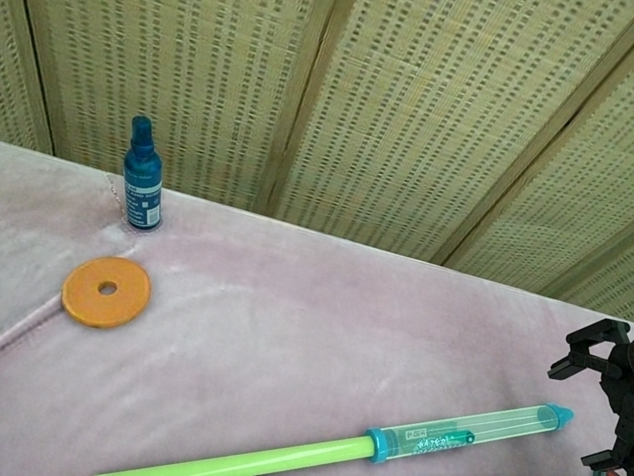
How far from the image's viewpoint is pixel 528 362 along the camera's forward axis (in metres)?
0.564

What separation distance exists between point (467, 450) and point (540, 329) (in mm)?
272

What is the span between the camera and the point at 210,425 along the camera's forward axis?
0.376 m

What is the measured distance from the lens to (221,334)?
1.443 feet

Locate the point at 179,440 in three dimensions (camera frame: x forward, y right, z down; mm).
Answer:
(360, -128, 188)

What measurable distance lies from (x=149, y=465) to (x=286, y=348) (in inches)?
6.88

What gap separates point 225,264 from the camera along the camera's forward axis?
0.504 metres

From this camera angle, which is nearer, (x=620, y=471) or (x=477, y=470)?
(x=477, y=470)

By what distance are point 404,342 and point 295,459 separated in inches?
8.59

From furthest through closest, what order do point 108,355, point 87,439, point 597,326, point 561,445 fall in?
point 561,445 → point 597,326 → point 108,355 → point 87,439

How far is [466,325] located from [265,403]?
1.066 feet

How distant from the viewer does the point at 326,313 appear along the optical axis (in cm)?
50.6

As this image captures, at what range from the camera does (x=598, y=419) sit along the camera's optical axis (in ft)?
1.760

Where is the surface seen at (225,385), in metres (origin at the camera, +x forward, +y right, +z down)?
(0.405, -0.096, 0.155)

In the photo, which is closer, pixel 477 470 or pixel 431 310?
pixel 477 470

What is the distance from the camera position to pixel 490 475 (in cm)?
43.5

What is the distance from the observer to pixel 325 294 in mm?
525
